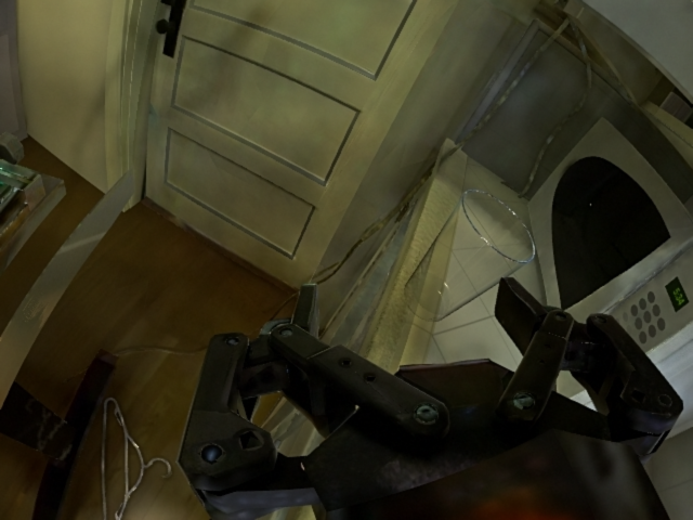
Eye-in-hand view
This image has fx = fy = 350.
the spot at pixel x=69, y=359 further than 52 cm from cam Yes.
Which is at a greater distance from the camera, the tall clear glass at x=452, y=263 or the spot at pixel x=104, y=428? The spot at pixel x=104, y=428.
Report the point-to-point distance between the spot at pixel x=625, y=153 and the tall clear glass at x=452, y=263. About 37.1 cm.
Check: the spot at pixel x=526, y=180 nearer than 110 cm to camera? Yes.
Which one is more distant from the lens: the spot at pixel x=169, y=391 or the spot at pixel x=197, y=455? The spot at pixel x=169, y=391.
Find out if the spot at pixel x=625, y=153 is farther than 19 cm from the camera Yes.
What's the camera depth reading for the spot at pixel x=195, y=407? About 8.1 cm.
